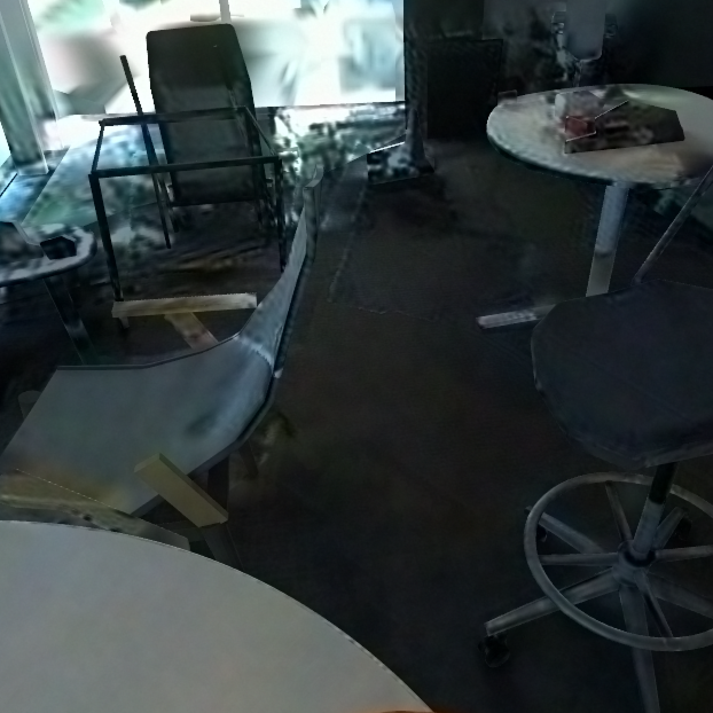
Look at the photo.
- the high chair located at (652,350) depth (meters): 1.3
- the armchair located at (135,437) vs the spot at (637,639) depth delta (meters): 0.4
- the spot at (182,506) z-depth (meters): 1.5
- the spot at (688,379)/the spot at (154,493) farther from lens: spot at (154,493)
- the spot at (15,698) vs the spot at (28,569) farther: spot at (28,569)
